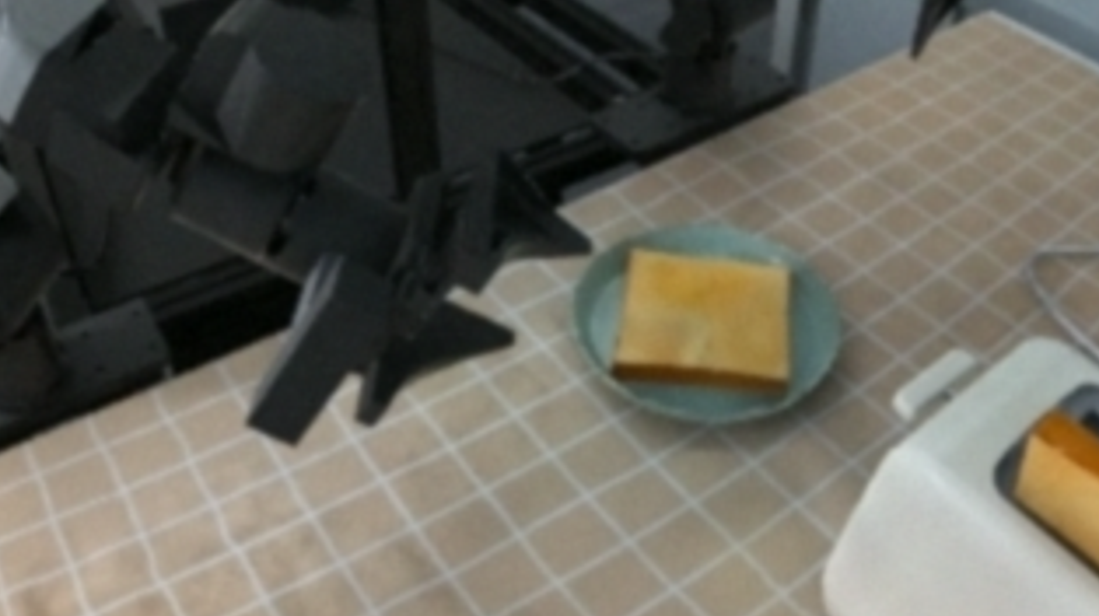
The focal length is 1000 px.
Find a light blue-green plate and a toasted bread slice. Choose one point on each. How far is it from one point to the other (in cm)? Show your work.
Light blue-green plate: at (806, 302), depth: about 67.8 cm
Toasted bread slice: at (1069, 477), depth: about 32.5 cm
Gap across the image: about 2.6 cm
Depth gap = 67.8 - 32.5 = 35.3 cm
Straight-line distance = sqrt(gap across the image^2 + depth gap^2) = sqrt(2.6^2 + 35.3^2) = 35.4 cm
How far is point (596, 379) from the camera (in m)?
0.638
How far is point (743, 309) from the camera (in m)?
0.653
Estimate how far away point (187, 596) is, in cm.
51.4
